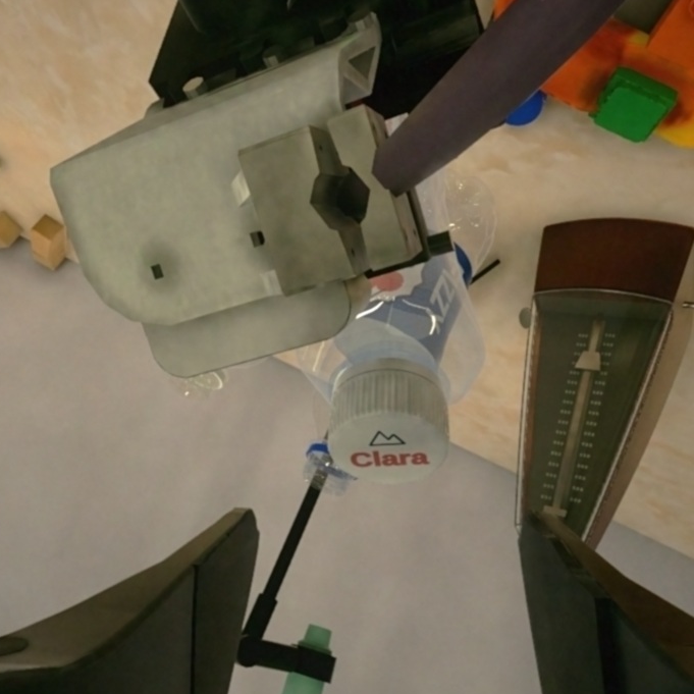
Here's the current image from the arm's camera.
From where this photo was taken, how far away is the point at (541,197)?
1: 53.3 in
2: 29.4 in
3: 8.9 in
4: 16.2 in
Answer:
4
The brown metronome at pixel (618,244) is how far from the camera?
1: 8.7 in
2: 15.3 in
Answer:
2
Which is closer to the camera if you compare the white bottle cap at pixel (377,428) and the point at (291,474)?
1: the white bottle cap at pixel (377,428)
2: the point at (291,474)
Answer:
1
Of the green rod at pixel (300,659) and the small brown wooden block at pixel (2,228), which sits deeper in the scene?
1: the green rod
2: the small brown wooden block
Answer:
2
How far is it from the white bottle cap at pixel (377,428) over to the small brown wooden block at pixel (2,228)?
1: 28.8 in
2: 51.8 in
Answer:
1
